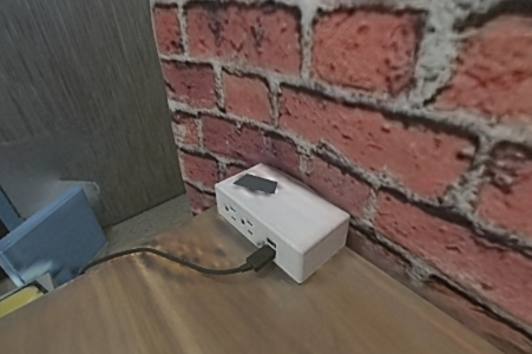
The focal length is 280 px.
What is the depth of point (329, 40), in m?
0.228
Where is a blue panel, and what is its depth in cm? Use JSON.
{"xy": [54, 230], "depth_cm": 114.9}
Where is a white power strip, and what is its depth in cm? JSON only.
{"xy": [289, 211], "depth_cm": 28.5}
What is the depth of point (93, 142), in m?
1.345
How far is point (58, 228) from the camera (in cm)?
116.4
